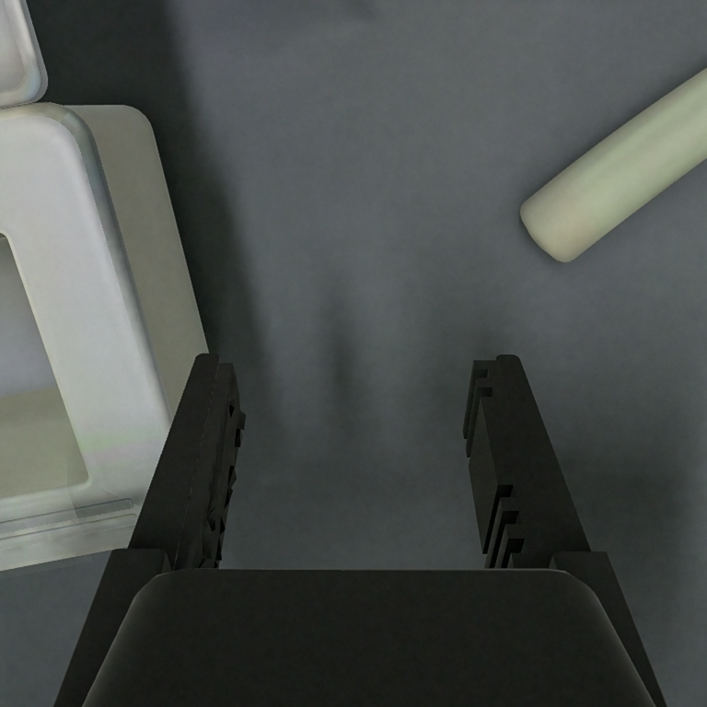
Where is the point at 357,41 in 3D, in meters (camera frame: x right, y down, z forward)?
(0.001, -0.084, 0.185)

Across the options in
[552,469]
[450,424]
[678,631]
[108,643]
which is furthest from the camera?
[678,631]

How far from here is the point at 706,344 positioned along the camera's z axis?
228mm

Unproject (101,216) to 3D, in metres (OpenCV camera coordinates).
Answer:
(-0.045, -0.024, 0.123)

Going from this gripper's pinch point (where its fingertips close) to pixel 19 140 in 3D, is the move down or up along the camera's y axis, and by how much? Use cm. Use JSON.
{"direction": "up", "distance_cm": 4.3}

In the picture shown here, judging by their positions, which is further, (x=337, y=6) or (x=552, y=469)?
(x=337, y=6)

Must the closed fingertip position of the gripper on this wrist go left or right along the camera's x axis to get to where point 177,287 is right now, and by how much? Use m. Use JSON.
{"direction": "left", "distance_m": 0.046}

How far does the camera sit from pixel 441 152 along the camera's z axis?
19.8cm

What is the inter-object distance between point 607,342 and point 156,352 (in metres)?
0.150

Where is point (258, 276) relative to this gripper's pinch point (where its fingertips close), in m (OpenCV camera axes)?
(-0.029, -0.030, 0.093)

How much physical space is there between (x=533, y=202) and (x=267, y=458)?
11.6 centimetres

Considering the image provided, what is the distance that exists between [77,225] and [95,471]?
0.164 ft

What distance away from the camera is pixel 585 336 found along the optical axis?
0.732 feet

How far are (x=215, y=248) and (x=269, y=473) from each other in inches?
3.05

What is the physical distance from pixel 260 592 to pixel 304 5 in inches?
7.11

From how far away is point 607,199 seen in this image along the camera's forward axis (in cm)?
18.0

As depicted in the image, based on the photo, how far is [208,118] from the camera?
7.41 inches

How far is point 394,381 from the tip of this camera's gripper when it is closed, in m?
0.111

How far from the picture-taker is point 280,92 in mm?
188

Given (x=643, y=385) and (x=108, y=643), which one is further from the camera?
(x=643, y=385)

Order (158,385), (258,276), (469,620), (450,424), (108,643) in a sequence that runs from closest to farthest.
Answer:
1. (469,620)
2. (108,643)
3. (158,385)
4. (258,276)
5. (450,424)

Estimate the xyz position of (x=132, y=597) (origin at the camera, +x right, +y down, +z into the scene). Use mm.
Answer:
(-23, 25, 72)

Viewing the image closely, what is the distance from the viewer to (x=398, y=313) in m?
0.214

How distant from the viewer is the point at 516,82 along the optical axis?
19.3 centimetres

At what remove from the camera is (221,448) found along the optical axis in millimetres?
96

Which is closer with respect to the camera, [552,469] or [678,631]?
[552,469]

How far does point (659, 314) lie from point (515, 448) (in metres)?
0.153
